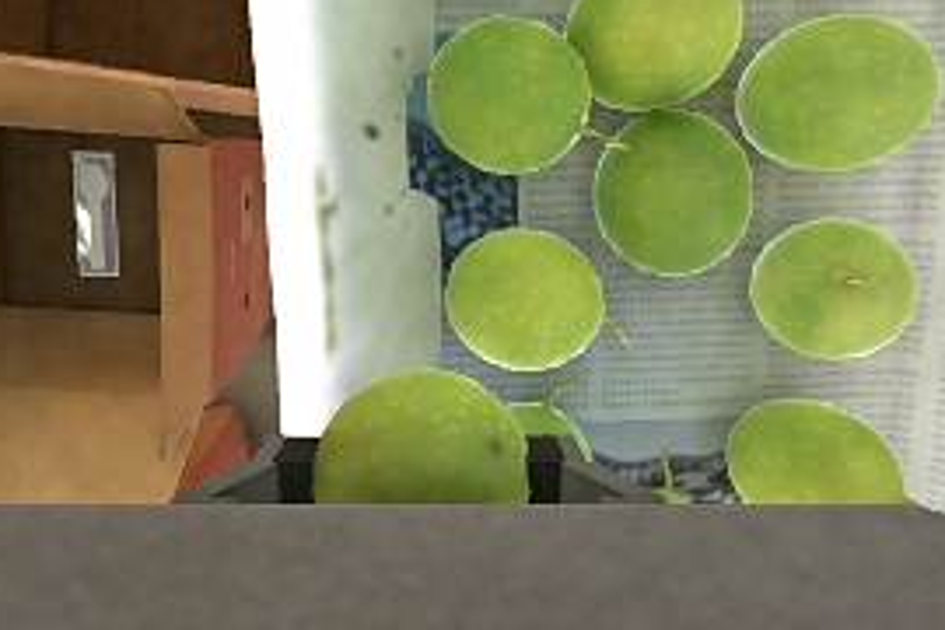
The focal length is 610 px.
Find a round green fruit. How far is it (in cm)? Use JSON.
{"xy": [820, 306], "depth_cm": 21.1}
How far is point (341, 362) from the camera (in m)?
0.210
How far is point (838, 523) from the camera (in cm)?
10.3
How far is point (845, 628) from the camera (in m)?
0.081
